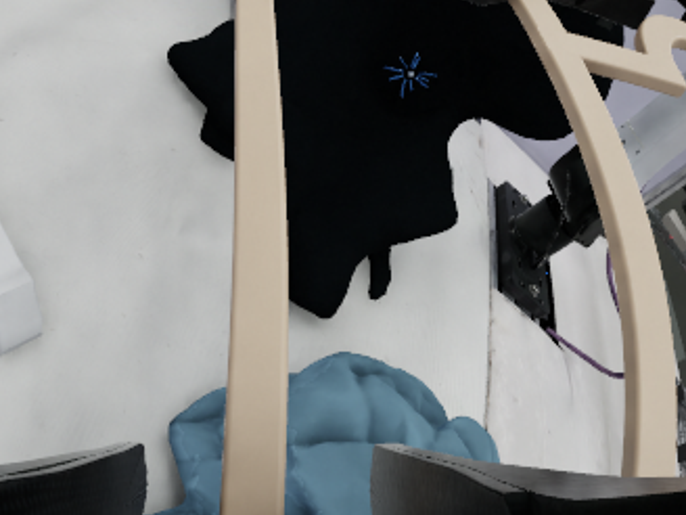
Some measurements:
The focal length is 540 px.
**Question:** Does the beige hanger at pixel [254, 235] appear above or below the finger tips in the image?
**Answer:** above

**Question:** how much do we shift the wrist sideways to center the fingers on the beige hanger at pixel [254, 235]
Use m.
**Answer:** right: 0.001m

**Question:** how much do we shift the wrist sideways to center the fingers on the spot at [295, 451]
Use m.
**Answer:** right: 0.013m

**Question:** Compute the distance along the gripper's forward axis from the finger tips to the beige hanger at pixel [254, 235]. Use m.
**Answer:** approx. 0.032m

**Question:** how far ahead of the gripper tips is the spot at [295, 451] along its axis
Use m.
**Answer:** approx. 0.083m

